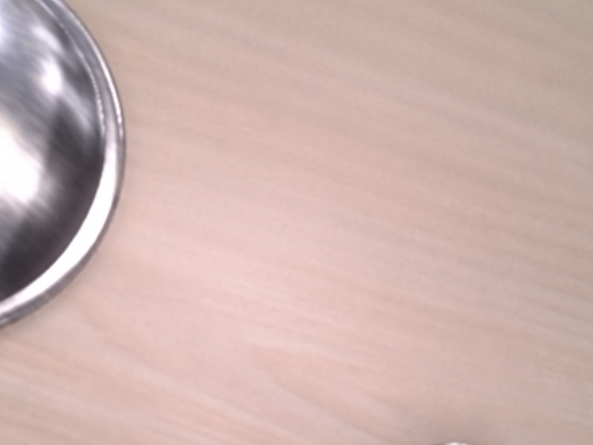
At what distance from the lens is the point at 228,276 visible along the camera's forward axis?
455 millimetres

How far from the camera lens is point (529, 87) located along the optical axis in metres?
0.518

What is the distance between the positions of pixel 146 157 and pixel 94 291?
54mm

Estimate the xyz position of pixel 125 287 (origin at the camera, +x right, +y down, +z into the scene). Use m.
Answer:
(-0.060, 0.023, 0.442)

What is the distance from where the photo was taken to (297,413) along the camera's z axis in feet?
1.477

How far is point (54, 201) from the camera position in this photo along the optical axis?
16.91 inches

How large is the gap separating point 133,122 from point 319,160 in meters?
0.072

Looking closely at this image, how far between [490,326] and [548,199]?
0.195ft

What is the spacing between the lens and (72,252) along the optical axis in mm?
433

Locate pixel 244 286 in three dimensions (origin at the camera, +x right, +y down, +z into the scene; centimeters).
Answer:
(-1.9, 2.3, 45.6)

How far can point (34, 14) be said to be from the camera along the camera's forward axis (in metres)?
0.448

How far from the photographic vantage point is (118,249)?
0.444 metres

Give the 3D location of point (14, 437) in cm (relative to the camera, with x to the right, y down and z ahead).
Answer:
(-9.5, 7.2, 41.5)

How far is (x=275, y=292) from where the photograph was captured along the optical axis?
18.09 inches

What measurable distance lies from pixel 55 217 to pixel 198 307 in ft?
0.199

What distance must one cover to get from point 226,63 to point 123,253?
0.085 m

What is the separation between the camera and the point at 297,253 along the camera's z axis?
1.531 feet
